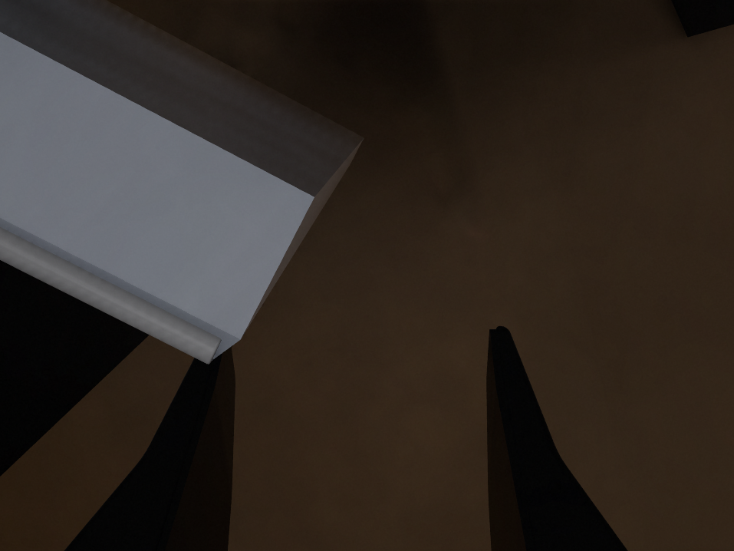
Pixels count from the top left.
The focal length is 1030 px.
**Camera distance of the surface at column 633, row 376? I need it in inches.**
28.8 in

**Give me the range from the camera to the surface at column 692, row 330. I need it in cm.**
72.8 cm

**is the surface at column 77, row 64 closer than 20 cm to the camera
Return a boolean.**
true

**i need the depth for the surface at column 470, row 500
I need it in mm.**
747 mm

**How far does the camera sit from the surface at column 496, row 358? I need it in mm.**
155 mm

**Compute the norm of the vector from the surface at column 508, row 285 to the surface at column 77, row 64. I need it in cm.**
64.0 cm

